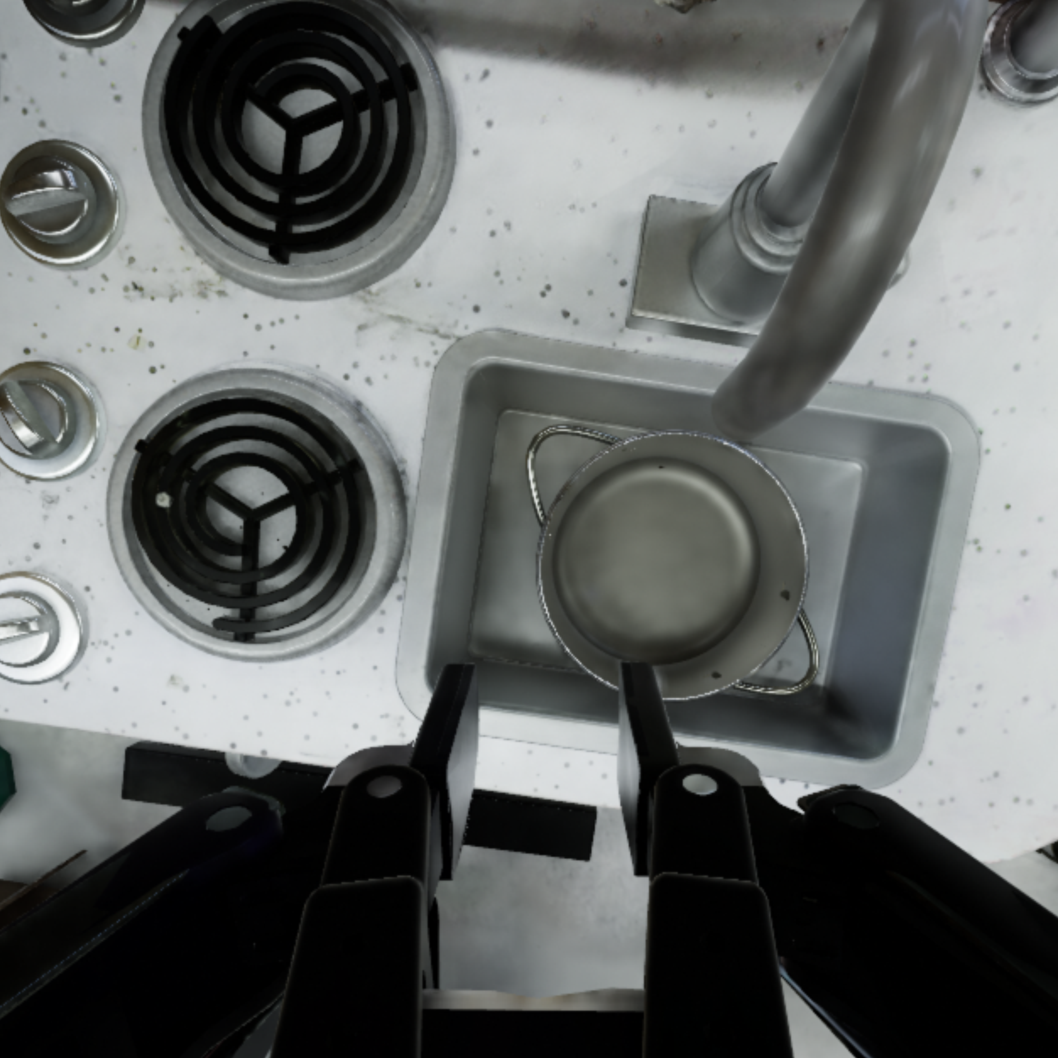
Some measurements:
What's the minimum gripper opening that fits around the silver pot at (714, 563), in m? 0.132
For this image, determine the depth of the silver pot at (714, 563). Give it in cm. 38.6
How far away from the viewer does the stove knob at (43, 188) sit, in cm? 28.6
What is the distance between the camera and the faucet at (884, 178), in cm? 12.1
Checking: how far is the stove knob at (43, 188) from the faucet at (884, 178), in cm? 33.2
